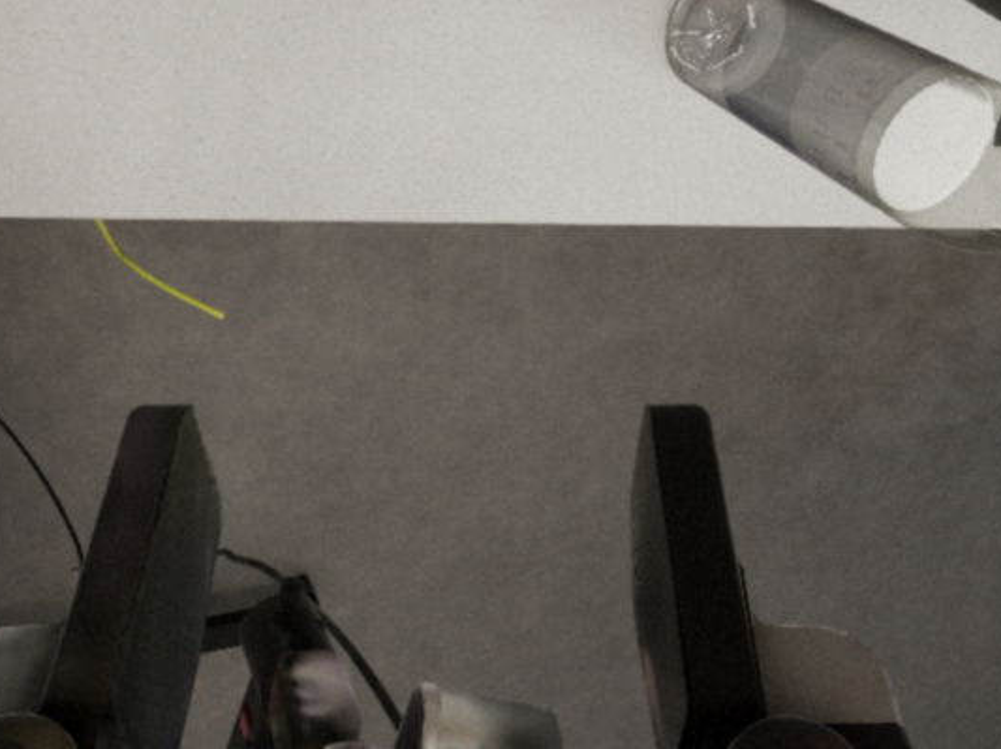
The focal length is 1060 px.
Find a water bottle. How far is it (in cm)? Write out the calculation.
Pixel: (855, 94)
Edges: (835, 182), (906, 39)
Size in pixels = √((906 − 835)² + (182 − 39)²) = 160 px
Physical size ≈ 7.1 cm
Depth = focal length × physical size / size in pixels = 1060 × 7.1 / 160 = 47.0 cm
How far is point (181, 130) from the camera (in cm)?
55.8
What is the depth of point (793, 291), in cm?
200.9
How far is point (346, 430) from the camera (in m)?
1.806
